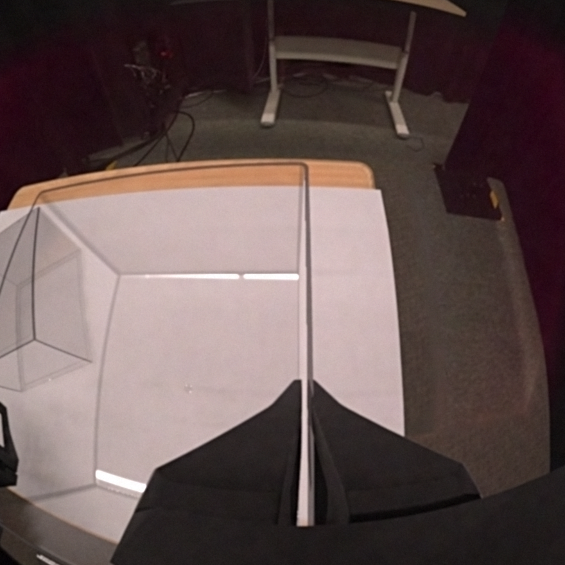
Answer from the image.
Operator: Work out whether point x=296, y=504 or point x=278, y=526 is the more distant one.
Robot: In terms of distance to the camera, between point x=296, y=504 and point x=278, y=526 the larger belongs to point x=296, y=504.
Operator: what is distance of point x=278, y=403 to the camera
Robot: The range from the camera to point x=278, y=403 is 73 millimeters.
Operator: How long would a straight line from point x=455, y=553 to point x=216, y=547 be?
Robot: The distance from point x=455, y=553 to point x=216, y=547 is 27 millimeters.
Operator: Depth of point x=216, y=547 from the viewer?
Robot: Seen from the camera, point x=216, y=547 lies at a depth of 24 millimeters.
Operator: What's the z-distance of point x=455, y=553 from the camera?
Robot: Relative to the camera, point x=455, y=553 sits at a depth of 20 millimeters.
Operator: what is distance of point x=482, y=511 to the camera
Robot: Point x=482, y=511 lies at roughly 24 millimeters from the camera.
